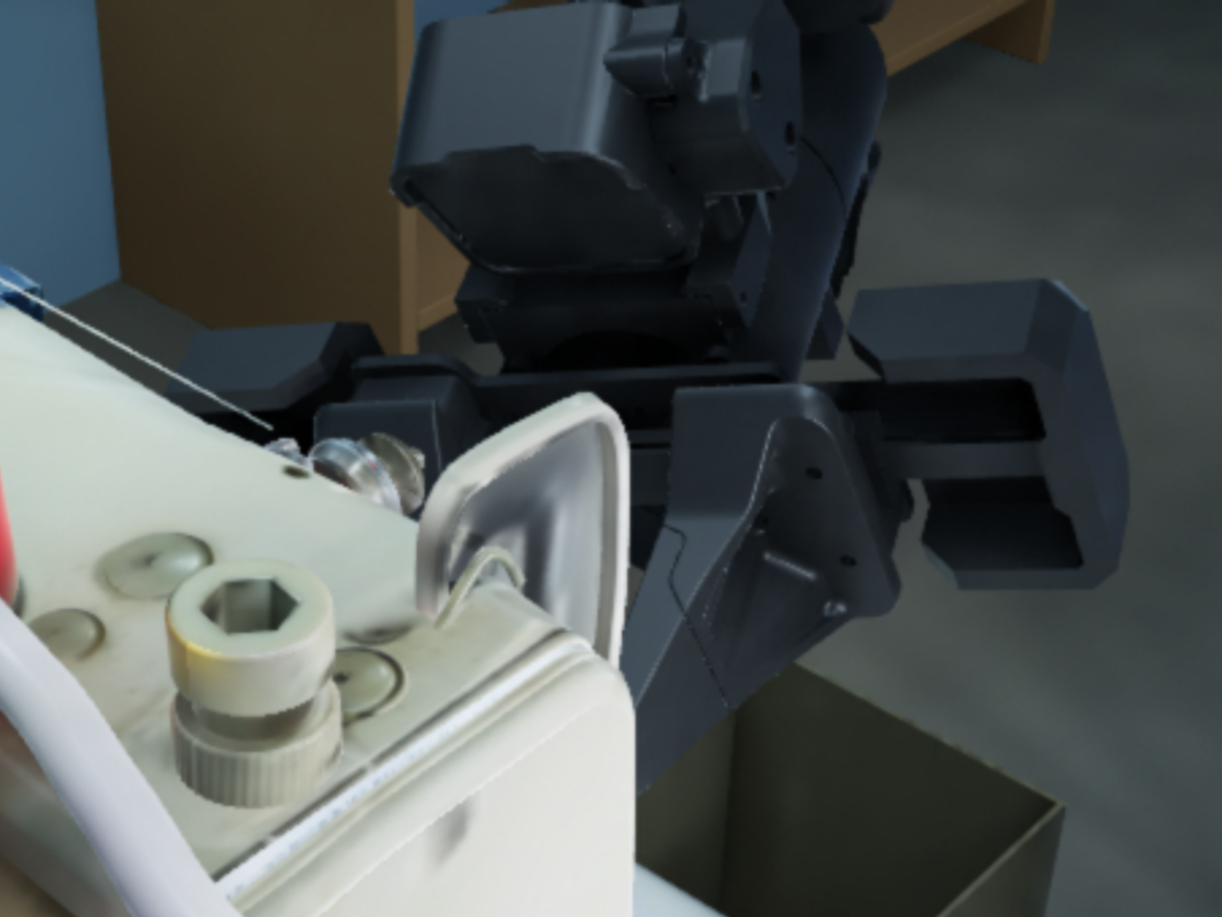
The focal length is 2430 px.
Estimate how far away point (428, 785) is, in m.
0.292
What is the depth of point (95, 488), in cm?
34.0
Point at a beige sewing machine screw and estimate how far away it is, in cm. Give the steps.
Pixel: (258, 612)
Opposite edges: (250, 557), (250, 740)
Apparent size = 740 - 557 = 183 px
Real size ~ 2.2 cm
Depth = focal length * real size / apparent size = 2430 * 2.2 / 183 = 29.2 cm
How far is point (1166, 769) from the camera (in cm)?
175.7
